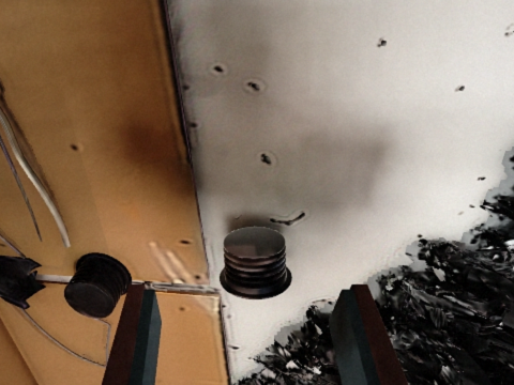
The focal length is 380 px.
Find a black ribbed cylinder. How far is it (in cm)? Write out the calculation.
Position in the image: (261, 277)
Endpoints: (255, 226), (255, 299)
Span in the image = 299 − 226 = 73 px
True span ≈ 3.8 cm
Depth = focal length × true span ÷ span in the image = 380 × 3.8 ÷ 73 = 19.8 cm
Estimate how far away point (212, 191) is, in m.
0.205
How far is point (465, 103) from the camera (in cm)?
15.8
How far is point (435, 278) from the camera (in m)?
0.199
